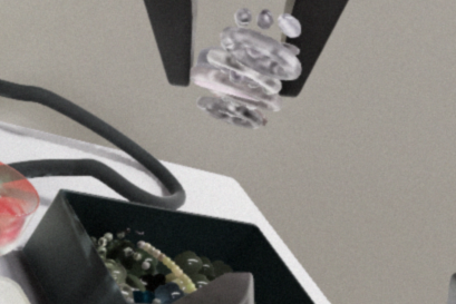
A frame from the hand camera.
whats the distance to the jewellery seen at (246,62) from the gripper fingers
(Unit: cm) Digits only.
4.0

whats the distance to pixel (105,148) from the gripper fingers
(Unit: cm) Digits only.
42.3

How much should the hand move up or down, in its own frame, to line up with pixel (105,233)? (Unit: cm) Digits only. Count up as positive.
-12.8

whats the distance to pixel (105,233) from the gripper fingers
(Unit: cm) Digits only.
30.2

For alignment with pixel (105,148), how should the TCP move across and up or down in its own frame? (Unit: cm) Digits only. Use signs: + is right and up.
[-12.0, -13.6]

